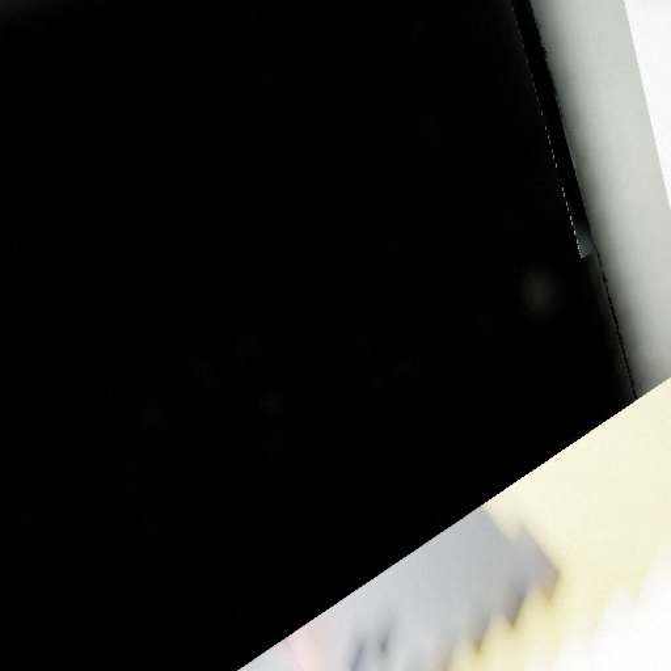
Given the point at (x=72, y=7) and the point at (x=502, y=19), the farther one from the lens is the point at (x=502, y=19).
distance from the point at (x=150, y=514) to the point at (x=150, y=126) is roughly one hundred forty-one centimetres
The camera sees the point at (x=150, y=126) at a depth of two hundred twenty-five centimetres.
